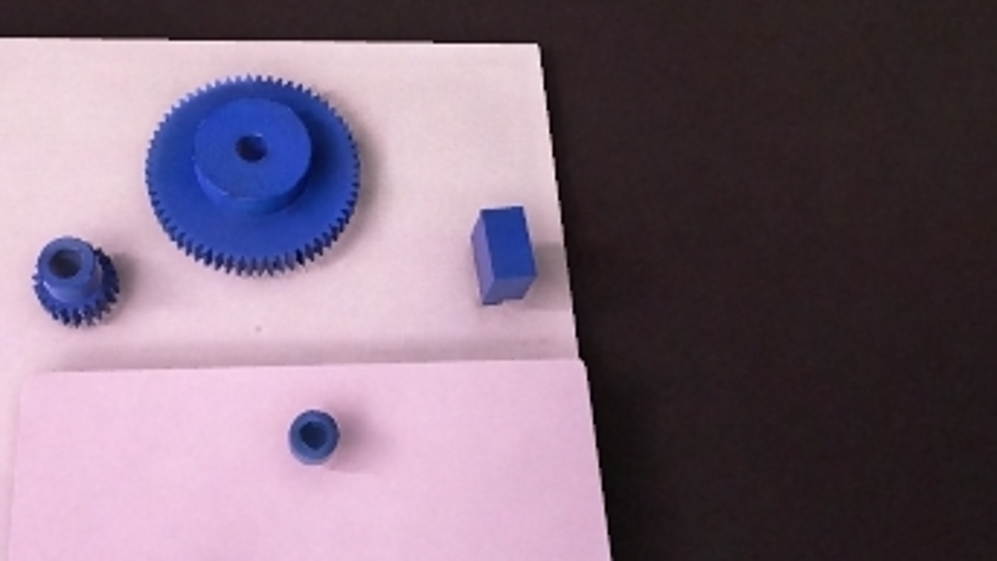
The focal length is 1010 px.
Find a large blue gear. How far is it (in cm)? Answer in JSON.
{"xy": [248, 204], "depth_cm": 28.1}
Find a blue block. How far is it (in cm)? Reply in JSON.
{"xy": [507, 274], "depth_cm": 27.2}
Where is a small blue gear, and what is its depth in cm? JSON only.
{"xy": [82, 277], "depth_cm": 26.5}
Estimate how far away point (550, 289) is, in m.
0.300
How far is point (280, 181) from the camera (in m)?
0.281
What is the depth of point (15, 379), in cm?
27.4
